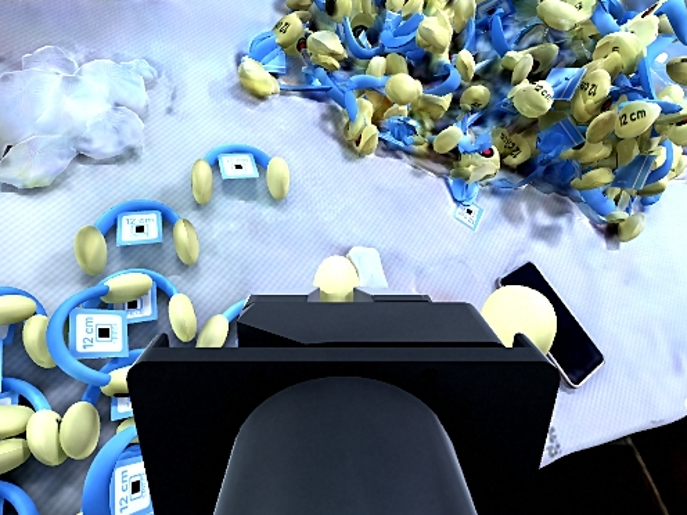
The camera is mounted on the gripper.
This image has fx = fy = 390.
### Estimate depth: the white crumpled scraps at pixel column 58, row 96.
A. 32.3 inches B. 16.3 inches
B

### Depth of pixel column 567, row 326 from the viewer?
A. 34.1 inches B. 12.4 inches C. 20.6 inches
C

### Tell me: pixel column 461, row 305 or the blue curved band at pixel column 93, row 337, which is nearer the camera?
A. pixel column 461, row 305 B. the blue curved band at pixel column 93, row 337
A

### What's the camera-distance offset of pixel column 564, row 170 beyond pixel column 240, row 168?
A. 5.2 inches B. 19.4 inches C. 2.7 inches D. 10.0 inches
A

### How much greater is the camera distance to pixel column 50, row 3 than to pixel column 63, row 151?
A. 3.9 inches B. 7.0 inches C. 21.9 inches D. 12.3 inches
A

